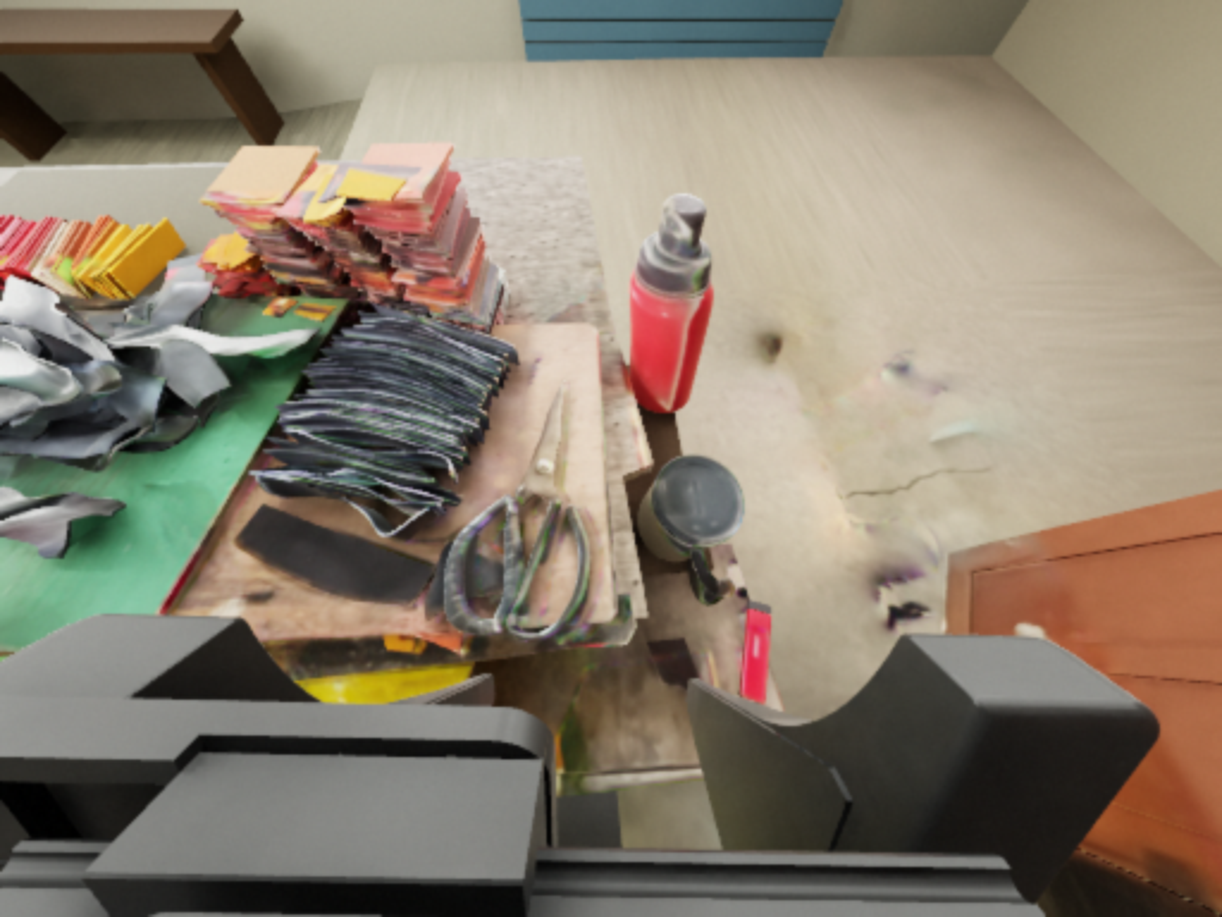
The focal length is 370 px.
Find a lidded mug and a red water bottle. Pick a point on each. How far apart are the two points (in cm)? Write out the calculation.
Lidded mug: at (695, 488), depth ≈ 37.3 cm
Red water bottle: at (679, 333), depth ≈ 38.5 cm
Offset in the image plane ≈ 16.0 cm
Depth offset = 38.5 - 37.3 = 1.2 cm
Straight-line distance = √(offset in the image plane² + depth offset²) = √(16.0² + 1.2²) = 16.0 cm
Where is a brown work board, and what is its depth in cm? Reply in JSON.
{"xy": [270, 617], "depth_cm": 28.4}
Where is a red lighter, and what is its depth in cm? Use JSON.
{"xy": [757, 610], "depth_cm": 42.6}
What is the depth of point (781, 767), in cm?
7.2
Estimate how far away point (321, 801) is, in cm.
2.9
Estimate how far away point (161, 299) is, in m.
0.413
